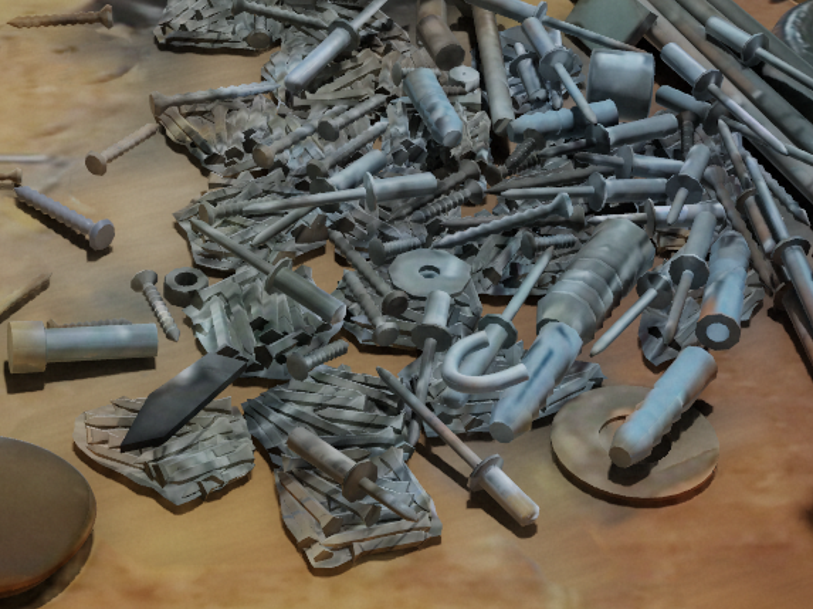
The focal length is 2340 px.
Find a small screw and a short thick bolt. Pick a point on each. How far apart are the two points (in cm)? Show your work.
Small screw: pixel (46, 20), depth ≈ 58.8 cm
Short thick bolt: pixel (50, 345), depth ≈ 47.8 cm
Gap in the image plane ≈ 7.9 cm
Depth gap = 58.8 - 47.8 = 11.0 cm
Distance = √(gap in the image plane² + depth gap²) = √(7.9² + 11.0²) = 13.5 cm
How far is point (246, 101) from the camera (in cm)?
56.2
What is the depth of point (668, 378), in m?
0.48
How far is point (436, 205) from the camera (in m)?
0.52
